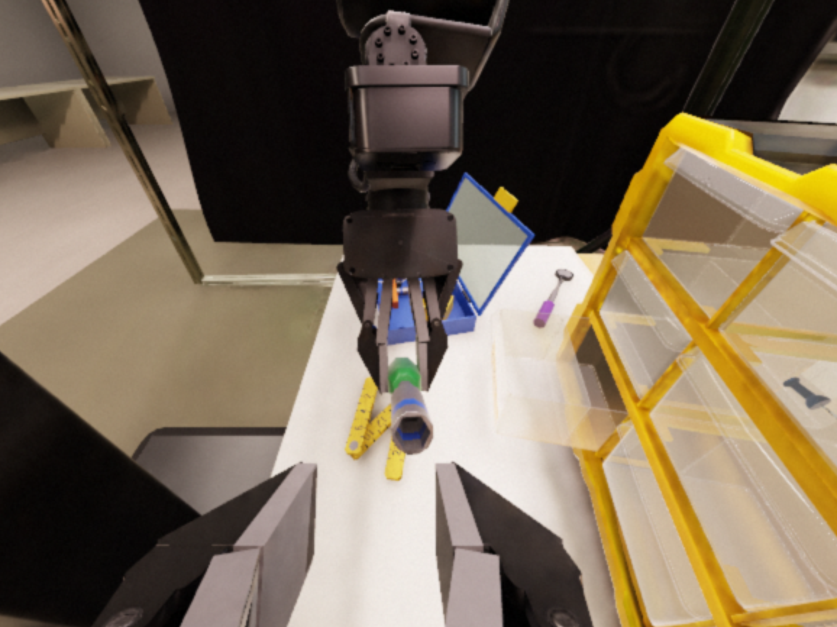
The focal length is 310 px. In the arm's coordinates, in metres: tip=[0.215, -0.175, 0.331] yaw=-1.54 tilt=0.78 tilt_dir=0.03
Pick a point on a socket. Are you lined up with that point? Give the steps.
Socket: at (416, 427)
Spot straight below the gripper: (394, 614)
Error right in the image ≈ 0.015 m
Error up in the image ≈ 0.049 m
Image right, in the arm's axes = (cos(yaw), sin(yaw)) = (cos(-1.54), sin(-1.54)) = (0.031, -1.000)
Image up, in the arm's axes = (-sin(yaw), cos(yaw)) = (1.000, 0.031)
Move = error right × image right + error up × image up = 0.015 × (0.031, -1.000) + 0.049 × (1.000, 0.031) = (0.049, -0.013) m
New position = tip + move = (0.215, -0.175) + (0.049, -0.013) = (0.264, -0.188) m
Distance to move = √(0.049² + (-0.013)²) = 0.051 m
Lined up (within 0.02 m)? 0.051 ≥ 0.02, so no
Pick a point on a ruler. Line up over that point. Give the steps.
Ruler: at (358, 442)
Spot straight below the gripper: (394, 614)
Error right in the image ≈ -0.042 m
Error up in the image ≈ 0.127 m
Image right, in the arm's axes = (cos(yaw), sin(yaw)) = (cos(-1.54), sin(-1.54)) = (0.031, -1.000)
Image up, in the arm's axes = (-sin(yaw), cos(yaw)) = (1.000, 0.031)
Move = error right × image right + error up × image up = -0.042 × (0.031, -1.000) + 0.127 × (1.000, 0.031) = (0.126, 0.046) m
New position = tip + move = (0.215, -0.175) + (0.126, 0.046) = (0.341, -0.129) m
Distance to move = √(0.126² + 0.046²) = 0.134 m
Lined up before the move (within 0.02 m)? 0.134 ≥ 0.02, so no
